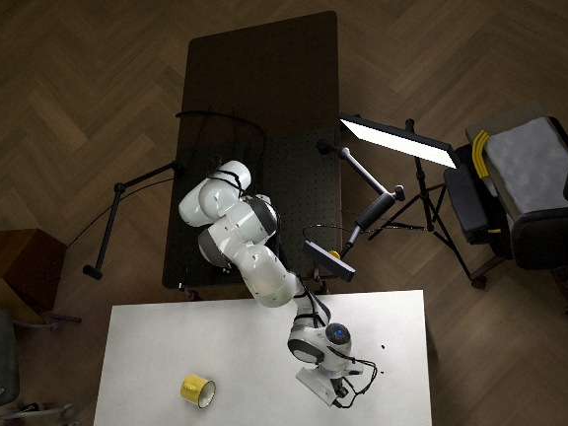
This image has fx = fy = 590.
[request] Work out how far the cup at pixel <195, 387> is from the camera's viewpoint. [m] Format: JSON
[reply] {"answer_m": 1.95}
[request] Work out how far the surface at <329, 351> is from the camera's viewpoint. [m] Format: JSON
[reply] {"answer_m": 1.63}
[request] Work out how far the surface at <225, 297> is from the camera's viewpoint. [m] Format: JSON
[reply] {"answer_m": 3.00}
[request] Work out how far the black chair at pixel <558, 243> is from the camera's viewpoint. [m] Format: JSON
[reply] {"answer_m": 1.97}
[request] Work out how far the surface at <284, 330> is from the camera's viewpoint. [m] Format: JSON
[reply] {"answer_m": 2.06}
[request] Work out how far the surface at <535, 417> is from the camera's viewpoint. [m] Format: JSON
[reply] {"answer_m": 2.39}
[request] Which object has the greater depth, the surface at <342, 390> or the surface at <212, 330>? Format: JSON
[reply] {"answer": "surface at <212, 330>"}
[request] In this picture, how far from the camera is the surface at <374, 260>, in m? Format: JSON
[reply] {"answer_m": 2.86}
